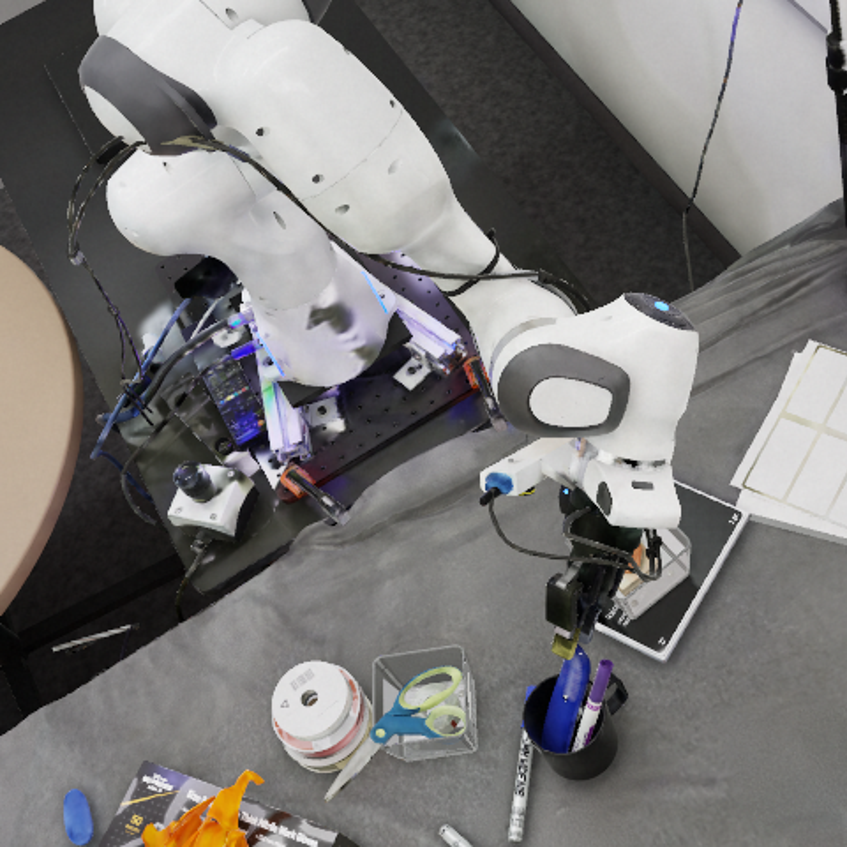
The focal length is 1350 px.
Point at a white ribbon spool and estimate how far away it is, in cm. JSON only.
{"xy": [293, 710], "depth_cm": 141.9}
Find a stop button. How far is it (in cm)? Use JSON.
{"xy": [200, 500], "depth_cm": 158.0}
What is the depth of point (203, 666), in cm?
154.0
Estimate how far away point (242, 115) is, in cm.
100.8
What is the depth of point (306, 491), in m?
1.60
